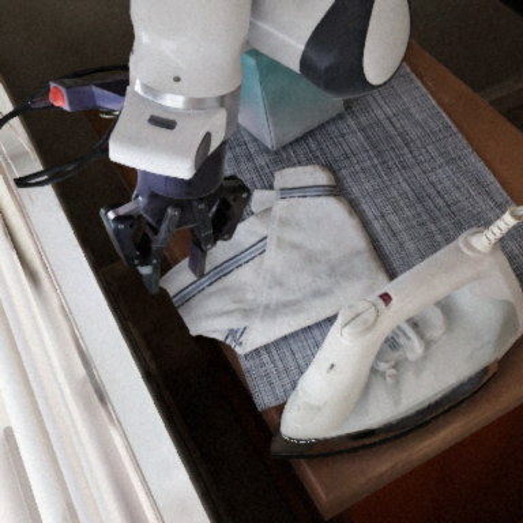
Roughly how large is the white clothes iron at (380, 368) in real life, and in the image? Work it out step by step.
Physical size ≈ 23.7 cm
Opposite edges: (275, 433), (518, 284)
Size in the image = √((518 − 275)² + (433 − 284)²) = 285 px
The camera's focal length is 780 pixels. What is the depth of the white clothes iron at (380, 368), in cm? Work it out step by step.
Depth = focal length × physical size ÷ size in the image = 780 × 23.7 ÷ 285 = 64.9 cm
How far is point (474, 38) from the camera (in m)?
1.664
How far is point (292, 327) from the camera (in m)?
0.736
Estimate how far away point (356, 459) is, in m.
0.654
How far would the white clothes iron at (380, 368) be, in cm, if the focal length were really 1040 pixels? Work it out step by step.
Depth = focal length × physical size ÷ size in the image = 1040 × 23.7 ÷ 285 = 86.5 cm
